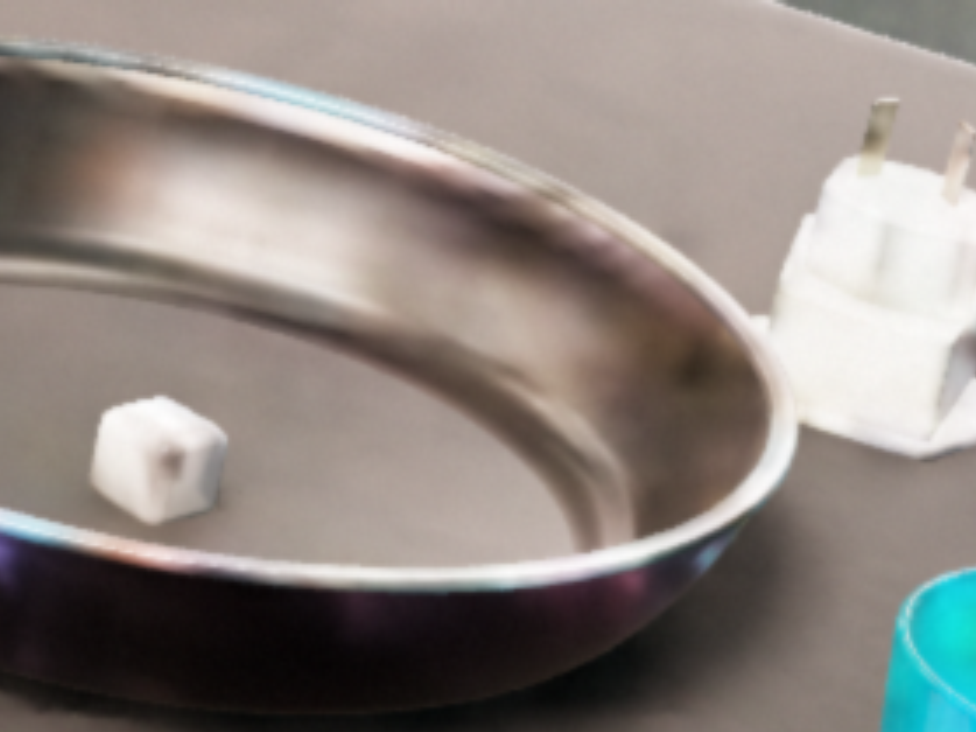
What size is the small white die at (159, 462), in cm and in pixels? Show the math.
Actual span ≈ 2.3 cm
Opposite edges: (94, 449), (219, 474)
Apparent span = √((219 − 94)² + (474 − 449)²) = 127 px
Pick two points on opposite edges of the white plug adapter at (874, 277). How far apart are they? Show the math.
Actual span ≈ 6.4 cm
Opposite edges: (863, 147), (890, 451)
Apparent span = √((890 − 863)² + (451 − 147)²) = 305 px
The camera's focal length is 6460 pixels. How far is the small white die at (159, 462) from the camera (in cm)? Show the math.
Depth = focal length × actual span ÷ apparent span = 6460 × 2.3 ÷ 127 = 117.0 cm
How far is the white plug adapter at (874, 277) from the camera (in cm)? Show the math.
Depth = focal length × actual span ÷ apparent span = 6460 × 6.4 ÷ 305 = 135.6 cm
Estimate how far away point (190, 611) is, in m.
1.102
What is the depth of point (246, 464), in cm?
122.4
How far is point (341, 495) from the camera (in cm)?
122.3
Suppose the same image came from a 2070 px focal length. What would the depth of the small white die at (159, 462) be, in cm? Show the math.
Depth = focal length × actual span ÷ apparent span = 2070 × 2.3 ÷ 127 = 37.5 cm
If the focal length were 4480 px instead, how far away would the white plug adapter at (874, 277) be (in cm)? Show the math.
Depth = focal length × actual span ÷ apparent span = 4480 × 6.4 ÷ 305 = 94.0 cm
